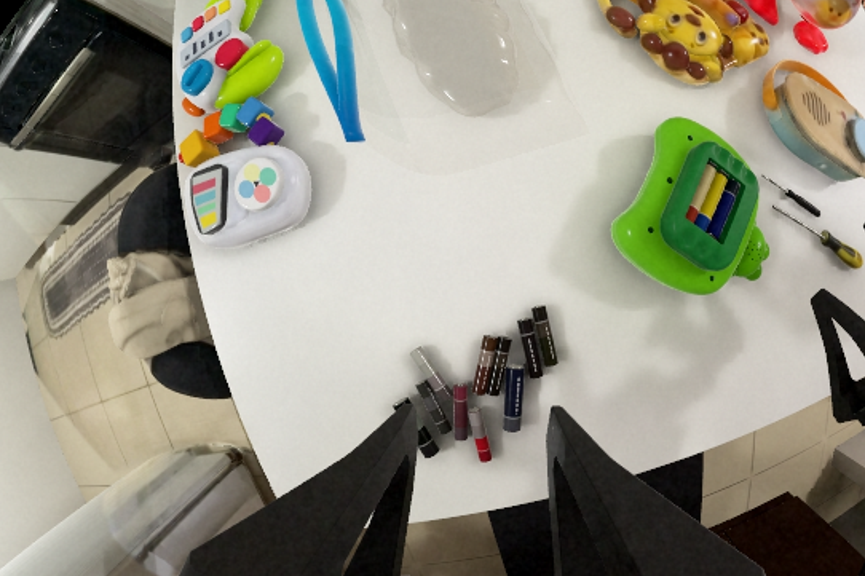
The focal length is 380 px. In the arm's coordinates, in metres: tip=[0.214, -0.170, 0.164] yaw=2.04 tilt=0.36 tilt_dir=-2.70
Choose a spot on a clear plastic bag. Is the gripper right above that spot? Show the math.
Clear plastic bag: at (439, 59)
Where the gripper would land: (484, 326)
Gap right in the image ≈ -0.026 m
Gap up in the image ≈ 0.180 m
Image right, in the arm's axes = (cos(yaw), sin(yaw)) = (cos(2.04), sin(2.04)) = (-0.452, 0.892)
Image up, in the arm's axes = (-sin(yaw), cos(yaw)) = (-0.892, -0.452)
Move = gap right * image right + gap up * image up = -0.026 * (-0.452, 0.892) + 0.180 * (-0.892, -0.452) = (-0.149, -0.105) m
Goal = tip + move = (0.214, -0.170) + (-0.149, -0.105) = (0.065, -0.275) m
Length of the move = sqrt((-0.149)^2 + (-0.105)^2) = 0.182 m
Lined up (within 0.02 m)? 0.182 >= 0.02, so no
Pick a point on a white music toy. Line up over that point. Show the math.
White music toy: at (241, 195)
Where the gripper would land: (484, 326)
Gap right in the image ≈ -0.173 m
Gap up in the image ≈ 0.103 m
Image right, in the arm's axes = (cos(yaw), sin(yaw)) = (cos(2.04), sin(2.04)) = (-0.452, 0.892)
Image up, in the arm's axes = (-sin(yaw), cos(yaw)) = (-0.892, -0.452)
Move = gap right * image right + gap up * image up = -0.173 * (-0.452, 0.892) + 0.103 * (-0.892, -0.452) = (-0.014, -0.201) m
Goal = tip + move = (0.214, -0.170) + (-0.014, -0.201) = (0.200, -0.371) m
Length of the move = sqrt((-0.014)^2 + (-0.201)^2) = 0.201 m
Already lined up (within 0.02 m)? 0.201 >= 0.02, so no
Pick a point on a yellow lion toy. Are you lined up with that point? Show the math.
Yellow lion toy: at (706, 27)
Where the gripper would land: (484, 326)
Gap right in the image ≈ 0.179 m
Gap up in the image ≈ 0.250 m
Image right, in the arm's axes = (cos(yaw), sin(yaw)) = (cos(2.04), sin(2.04)) = (-0.452, 0.892)
Image up, in the arm's axes = (-sin(yaw), cos(yaw)) = (-0.892, -0.452)
Move = gap right * image right + gap up * image up = 0.179 * (-0.452, 0.892) + 0.250 * (-0.892, -0.452) = (-0.304, 0.047) m
Goal = tip + move = (0.214, -0.170) + (-0.304, 0.047) = (-0.090, -0.123) m
Length of the move = sqrt((-0.304)^2 + 0.047^2) = 0.308 m
Lined up (within 0.02 m)? 0.308 >= 0.02, so no
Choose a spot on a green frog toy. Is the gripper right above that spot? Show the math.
Green frog toy: at (669, 179)
Where the gripper would land: (484, 326)
Gap right in the image ≈ 0.121 m
Gap up in the image ≈ 0.106 m
Image right, in the arm's axes = (cos(yaw), sin(yaw)) = (cos(2.04), sin(2.04)) = (-0.452, 0.892)
Image up, in the arm's axes = (-sin(yaw), cos(yaw)) = (-0.892, -0.452)
Move = gap right * image right + gap up * image up = 0.121 * (-0.452, 0.892) + 0.106 * (-0.892, -0.452) = (-0.149, 0.060) m
Goal = tip + move = (0.214, -0.170) + (-0.149, 0.060) = (0.065, -0.110) m
Length of the move = sqrt((-0.149)^2 + 0.060^2) = 0.161 m
Lined up (within 0.02 m)? 0.161 >= 0.02, so no
